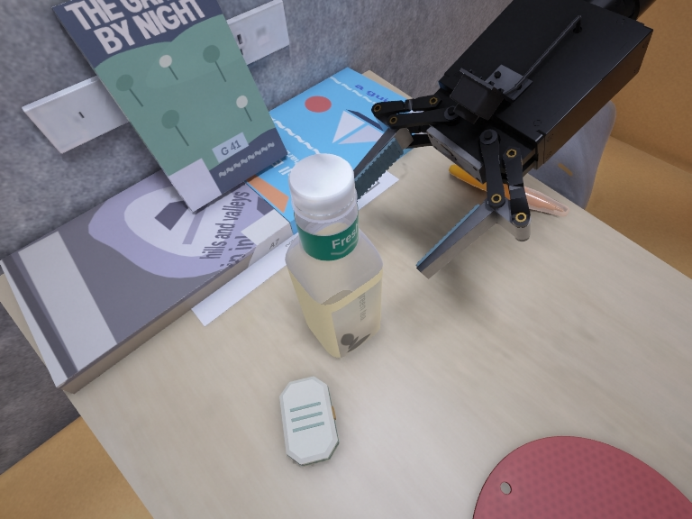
From the camera, how far is the green book @ (201, 109), in mm?
=> approx. 405 millimeters
From the camera, how far is the grey book @ (142, 258), in mm?
=> approx. 410 millimeters
From the camera, how far is the small white case @ (318, 423), in mm?
=> approx. 306 millimeters
From the camera, how far is the pale yellow drink bottle @ (345, 277), in mm?
=> approx. 252 millimeters
From the camera, how far is the point at (13, 4), in mm?
=> approx. 310 millimeters
